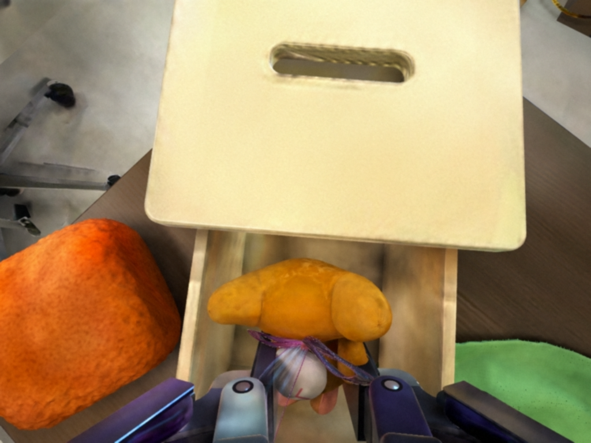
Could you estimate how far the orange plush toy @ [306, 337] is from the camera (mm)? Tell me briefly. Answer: Looks like 97 mm.
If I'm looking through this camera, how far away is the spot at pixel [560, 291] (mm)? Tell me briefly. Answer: Its depth is about 215 mm.
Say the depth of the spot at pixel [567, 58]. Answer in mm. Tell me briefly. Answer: Somewhere near 1043 mm.
